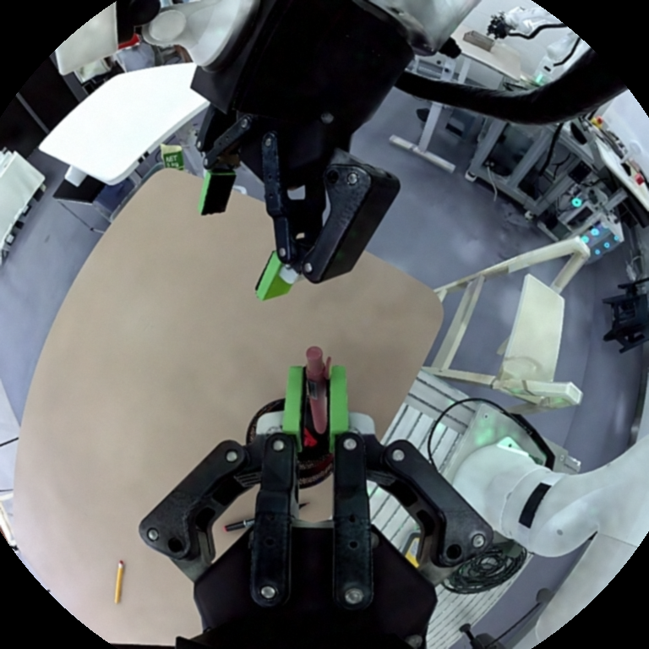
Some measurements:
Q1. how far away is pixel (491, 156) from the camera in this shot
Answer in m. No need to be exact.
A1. 1.26m

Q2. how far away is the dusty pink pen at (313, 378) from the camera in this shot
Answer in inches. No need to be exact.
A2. 5in

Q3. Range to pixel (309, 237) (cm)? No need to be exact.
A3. 14cm

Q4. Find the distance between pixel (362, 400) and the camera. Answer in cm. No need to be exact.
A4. 31cm

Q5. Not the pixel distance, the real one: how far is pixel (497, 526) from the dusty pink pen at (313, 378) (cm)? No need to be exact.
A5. 38cm

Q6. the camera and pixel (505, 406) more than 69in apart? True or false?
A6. False

